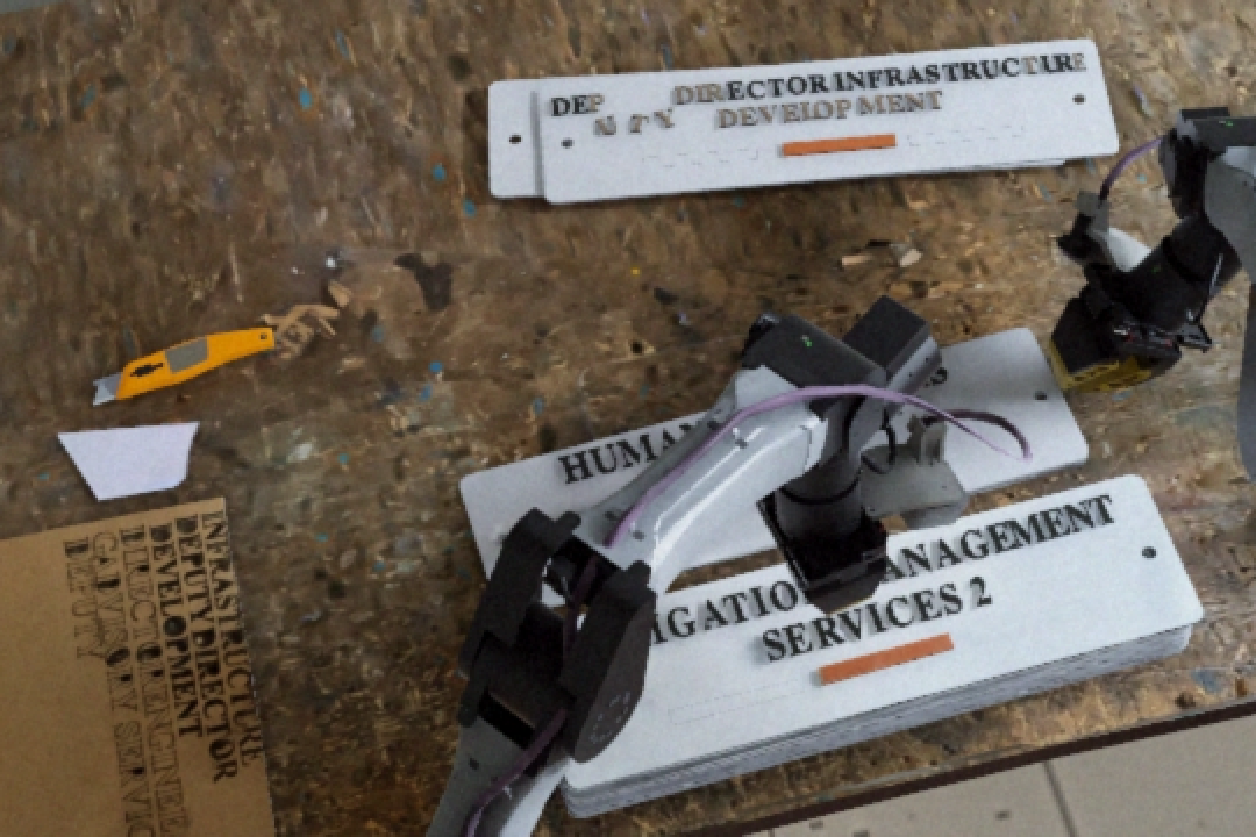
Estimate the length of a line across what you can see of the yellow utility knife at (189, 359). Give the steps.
Real size ≈ 14.3 cm
Endpoints: (97, 390), (271, 332)
Size in the image = sqrt((271 - 97)^2 + (390 - 332)^2) = 183 px
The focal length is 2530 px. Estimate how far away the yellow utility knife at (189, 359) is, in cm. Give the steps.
Depth = focal length * real size / size in the image = 2530 * 14.3 / 183 = 197.7 cm
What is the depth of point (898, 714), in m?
1.784
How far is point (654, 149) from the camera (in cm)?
209.3
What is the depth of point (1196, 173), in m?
1.773
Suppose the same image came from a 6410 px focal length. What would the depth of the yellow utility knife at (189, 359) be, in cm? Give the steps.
Depth = focal length * real size / size in the image = 6410 * 14.3 / 183 = 500.9 cm
